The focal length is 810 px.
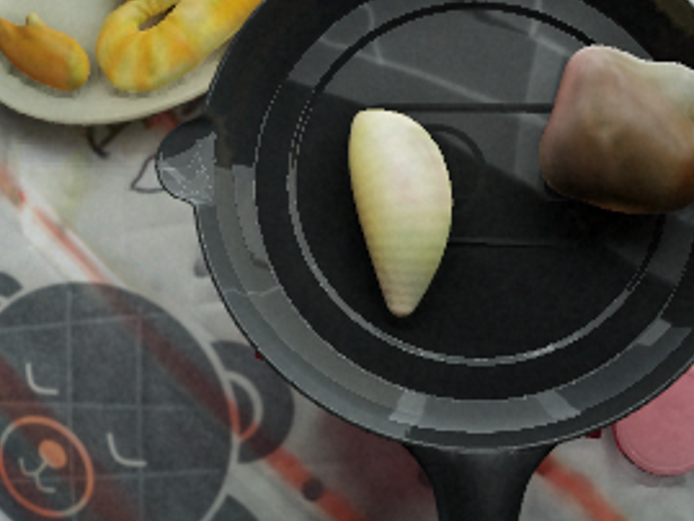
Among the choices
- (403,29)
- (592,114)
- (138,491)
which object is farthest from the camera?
(138,491)

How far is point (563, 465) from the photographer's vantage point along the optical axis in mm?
303

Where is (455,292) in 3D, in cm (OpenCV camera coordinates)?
(3.0, 0.9, 22.2)

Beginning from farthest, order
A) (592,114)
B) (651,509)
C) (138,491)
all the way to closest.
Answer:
(138,491)
(651,509)
(592,114)

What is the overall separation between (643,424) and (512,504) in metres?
0.127

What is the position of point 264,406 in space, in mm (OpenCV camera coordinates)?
(-34, 59, 324)

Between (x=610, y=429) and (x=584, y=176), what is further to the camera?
(x=610, y=429)

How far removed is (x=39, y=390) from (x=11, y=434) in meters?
0.025

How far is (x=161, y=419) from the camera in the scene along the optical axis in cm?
32.8

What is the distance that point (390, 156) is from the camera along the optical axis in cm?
20.9

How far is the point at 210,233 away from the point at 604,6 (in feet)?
0.438

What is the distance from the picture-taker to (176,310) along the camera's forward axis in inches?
13.22

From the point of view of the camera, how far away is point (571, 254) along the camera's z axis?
22.0cm

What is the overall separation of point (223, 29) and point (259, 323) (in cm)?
17.3

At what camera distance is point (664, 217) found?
21.6 centimetres

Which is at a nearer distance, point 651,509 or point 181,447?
point 651,509

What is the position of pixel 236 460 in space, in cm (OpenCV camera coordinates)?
(-4.6, 8.0, 32.1)

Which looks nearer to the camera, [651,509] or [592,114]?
[592,114]

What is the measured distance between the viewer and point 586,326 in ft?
0.705

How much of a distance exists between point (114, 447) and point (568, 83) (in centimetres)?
23.5

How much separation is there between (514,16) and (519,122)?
0.113ft

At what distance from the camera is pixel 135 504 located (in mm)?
323

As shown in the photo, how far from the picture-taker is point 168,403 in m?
0.329
